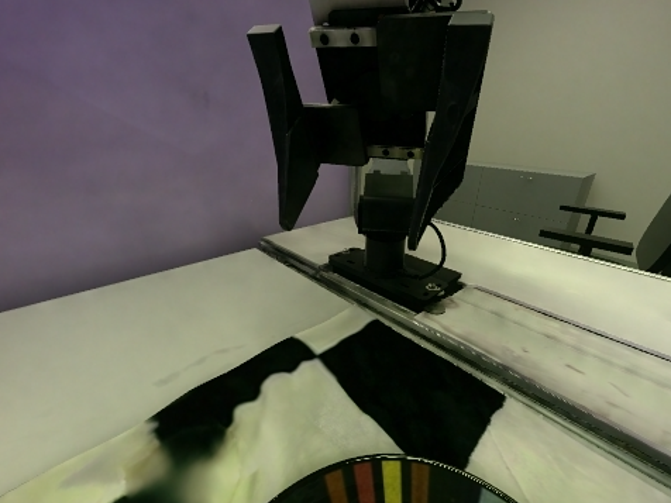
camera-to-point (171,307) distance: 0.421 metres
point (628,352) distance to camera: 0.304 metres
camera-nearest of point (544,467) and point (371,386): point (544,467)
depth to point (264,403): 0.247 metres
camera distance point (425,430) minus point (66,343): -0.134 metres
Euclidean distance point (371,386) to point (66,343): 0.345 metres
